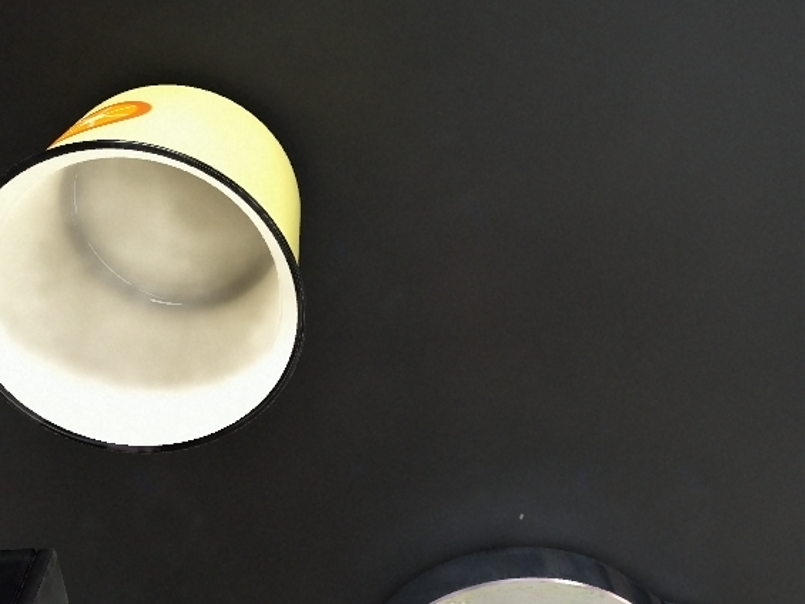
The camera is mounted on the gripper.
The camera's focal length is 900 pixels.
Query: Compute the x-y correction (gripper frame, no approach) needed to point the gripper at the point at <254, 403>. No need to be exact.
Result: It's 4 cm to the left and 7 cm down in the gripper's frame.
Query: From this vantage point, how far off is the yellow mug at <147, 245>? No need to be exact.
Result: Approximately 32 cm.
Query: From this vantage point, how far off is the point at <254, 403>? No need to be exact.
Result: Approximately 26 cm.
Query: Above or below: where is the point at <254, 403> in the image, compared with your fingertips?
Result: The point at <254, 403> appears above the fingertips in the image.
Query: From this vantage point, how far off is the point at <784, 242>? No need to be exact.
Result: Approximately 33 cm.
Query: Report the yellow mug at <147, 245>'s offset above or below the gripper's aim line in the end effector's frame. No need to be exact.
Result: It's 5 cm down in the gripper's frame.
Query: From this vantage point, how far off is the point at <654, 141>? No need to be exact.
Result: Approximately 31 cm.
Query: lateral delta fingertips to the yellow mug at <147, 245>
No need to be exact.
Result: Something like 8 cm to the left.
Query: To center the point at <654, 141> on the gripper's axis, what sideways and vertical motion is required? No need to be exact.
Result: The sideways and vertical offset from the gripper's axis to the point at <654, 141> is 10 cm to the right and 2 cm down.
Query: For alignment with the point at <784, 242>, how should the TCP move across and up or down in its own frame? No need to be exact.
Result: The in-plane displacement from the gripper axis to the point at <784, 242> amounts to 15 cm to the right and 6 cm down.
